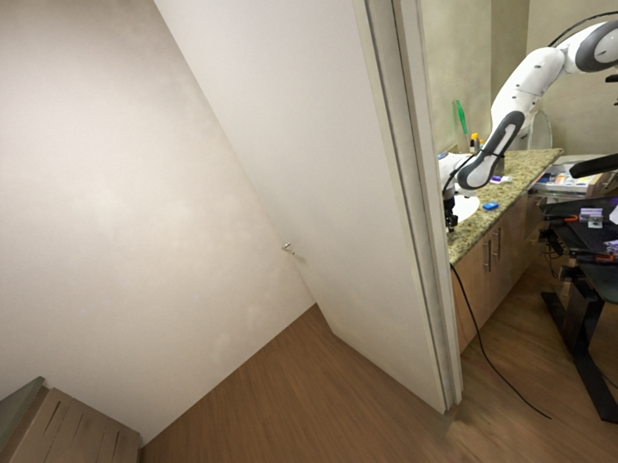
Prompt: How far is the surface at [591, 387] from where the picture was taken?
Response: 98.2 centimeters

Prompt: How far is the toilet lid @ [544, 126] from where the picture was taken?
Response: 178.8 centimeters

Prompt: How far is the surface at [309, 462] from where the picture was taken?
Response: 117.6 centimeters

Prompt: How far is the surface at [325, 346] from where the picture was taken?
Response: 169.7 centimeters

